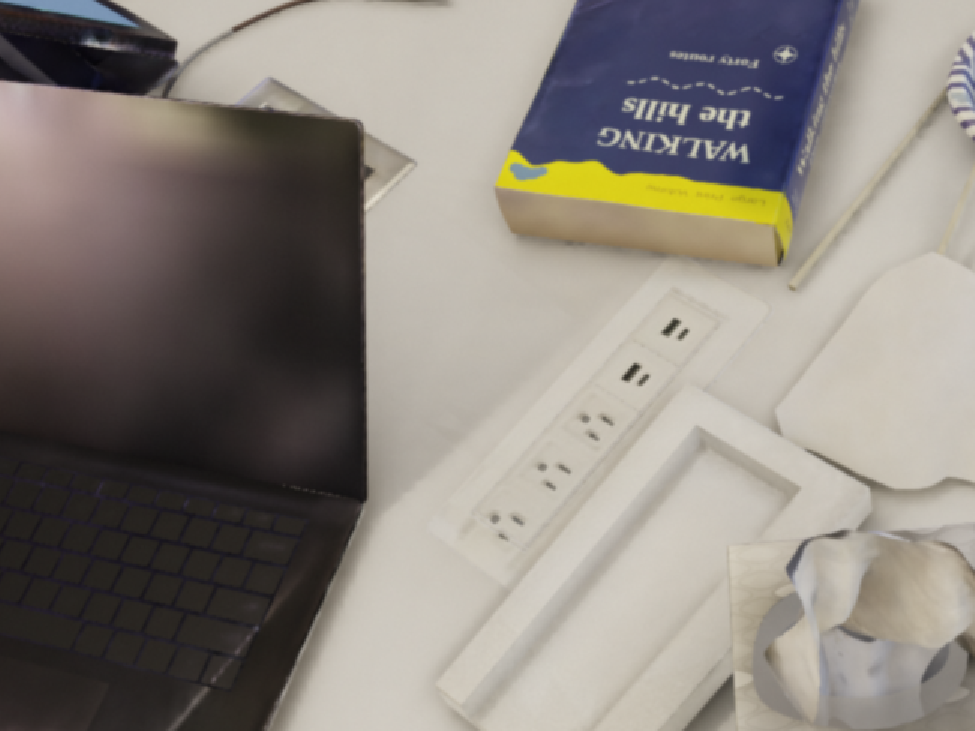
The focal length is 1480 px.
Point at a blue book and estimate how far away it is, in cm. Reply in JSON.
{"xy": [723, 134], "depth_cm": 91.4}
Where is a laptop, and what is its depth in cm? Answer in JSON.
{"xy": [162, 568], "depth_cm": 83.0}
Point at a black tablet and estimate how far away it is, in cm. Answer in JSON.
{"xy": [48, 47], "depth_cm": 105.4}
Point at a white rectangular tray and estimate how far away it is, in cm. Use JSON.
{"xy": [576, 647], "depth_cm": 76.5}
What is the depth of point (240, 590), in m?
0.81
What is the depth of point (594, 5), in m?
1.00
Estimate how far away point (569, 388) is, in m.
0.87
